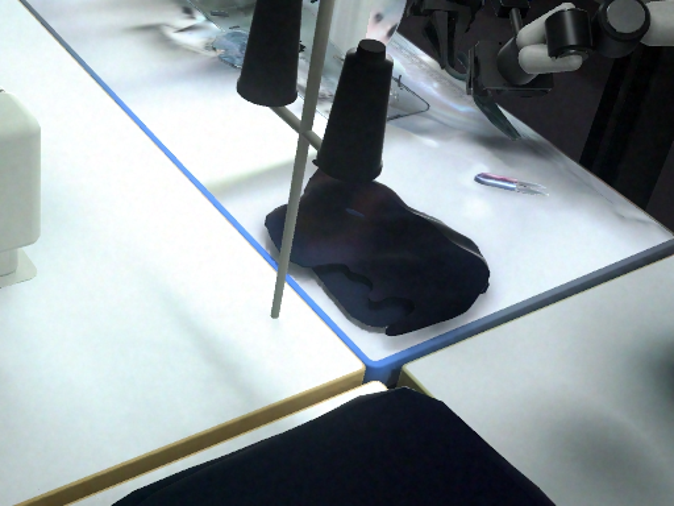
### Out of the dark garment near (402,245) and the surface at (281,488), which one is the farther away?
The dark garment near (402,245).

### is the thread snips near (485,179) nearer to camera compared to the surface at (658,393)
Return a boolean.
False

### In this picture, how far from the camera is the surface at (467,251)?
1.31 m.

### What distance is there between the thread snips near (485,179) and the surface at (556,465)?
0.50 m.

### What is the depth value of the surface at (595,498)?
1.07 m.

